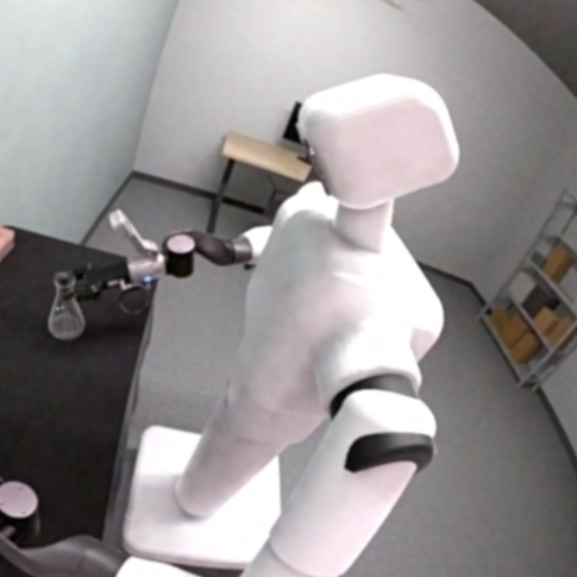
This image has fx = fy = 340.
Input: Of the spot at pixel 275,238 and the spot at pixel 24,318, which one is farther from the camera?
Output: spot at pixel 24,318
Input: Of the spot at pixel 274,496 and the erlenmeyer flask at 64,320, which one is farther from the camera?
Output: spot at pixel 274,496
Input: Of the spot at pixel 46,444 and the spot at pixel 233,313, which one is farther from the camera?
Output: spot at pixel 233,313
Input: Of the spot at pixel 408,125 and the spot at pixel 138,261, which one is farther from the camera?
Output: spot at pixel 138,261
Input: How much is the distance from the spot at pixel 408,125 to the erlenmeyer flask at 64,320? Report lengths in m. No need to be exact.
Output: 0.70
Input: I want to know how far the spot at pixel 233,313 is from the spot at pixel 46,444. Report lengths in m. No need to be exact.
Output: 1.65
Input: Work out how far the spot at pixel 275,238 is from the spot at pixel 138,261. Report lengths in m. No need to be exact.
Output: 0.35
